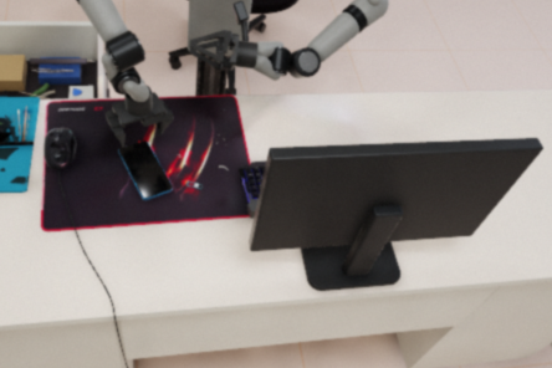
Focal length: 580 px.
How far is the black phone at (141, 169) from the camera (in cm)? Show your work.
Physical size ≈ 7.6 cm
Edge pixels: (131, 175), (158, 161)
Apparent size = √((158 - 131)² + (175 - 161)²) = 30 px
Distance from the camera = focal length × physical size / apparent size = 580 × 7.6 / 30 = 146.9 cm
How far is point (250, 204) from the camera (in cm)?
134.7
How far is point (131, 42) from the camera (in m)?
1.09
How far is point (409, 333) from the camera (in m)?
1.95
